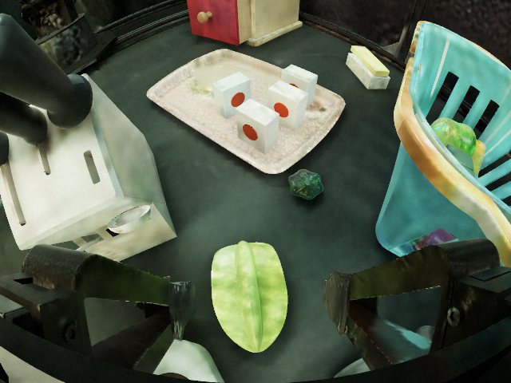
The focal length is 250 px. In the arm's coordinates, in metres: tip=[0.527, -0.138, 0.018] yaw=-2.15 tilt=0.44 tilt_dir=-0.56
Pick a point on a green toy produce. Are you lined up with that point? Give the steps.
Green toy produce: at (241, 282)
Spot straight below the gripper: (260, 302)
Gap right in the picture ~ -0.012 m
Gap up in the picture ~ 0.011 m
Picture right, in the arm's axes = (cos(yaw), sin(yaw)) = (cos(-2.15), sin(-2.15)) = (-0.547, -0.837)
Picture up, in the arm's axes = (-sin(yaw), cos(yaw)) = (0.837, -0.547)
Move = gap right * picture right + gap up * picture up = -0.012 * (-0.547, -0.837) + 0.011 * (0.837, -0.547) = (0.016, 0.004) m
Target = tip + move = (0.527, -0.138) + (0.016, 0.004) = (0.543, -0.134) m
Length of the move = sqrt(0.016**2 + 0.004**2) = 0.016 m
Lined up (within 0.02 m)? 0.016 < 0.02, so yes
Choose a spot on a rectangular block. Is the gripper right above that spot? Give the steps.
Rectangular block: at (373, 74)
Spot straight below the gripper: (260, 302)
Gap right in the picture ~ 0.156 m
Gap up in the picture ~ 0.266 m
Picture right, in the arm's axes = (cos(yaw), sin(yaw)) = (cos(-2.15), sin(-2.15)) = (-0.547, -0.837)
Picture up, in the arm's axes = (-sin(yaw), cos(yaw)) = (0.837, -0.547)
Move = gap right * picture right + gap up * picture up = 0.156 * (-0.547, -0.837) + 0.266 * (0.837, -0.547) = (0.137, -0.276) m
Target = tip + move = (0.527, -0.138) + (0.137, -0.276) = (0.664, -0.414) m
Length of the move = sqrt(0.137**2 + (-0.276)**2) = 0.308 m
Lined up (within 0.02 m)? 0.308 >= 0.02, so no
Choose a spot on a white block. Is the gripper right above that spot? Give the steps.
White block: at (284, 99)
Spot straight below the gripper: (260, 302)
Gap right in the picture ~ 0.025 m
Gap up in the picture ~ 0.176 m
Picture right, in the arm's axes = (cos(yaw), sin(yaw)) = (cos(-2.15), sin(-2.15)) = (-0.547, -0.837)
Picture up, in the arm's axes = (-sin(yaw), cos(yaw)) = (0.837, -0.547)
Move = gap right * picture right + gap up * picture up = 0.025 * (-0.547, -0.837) + 0.176 * (0.837, -0.547) = (0.134, -0.117) m
Target = tip + move = (0.527, -0.138) + (0.134, -0.117) = (0.661, -0.255) m
Length of the move = sqrt(0.134**2 + (-0.117)**2) = 0.178 m
Lined up (within 0.02 m)? 0.178 >= 0.02, so no
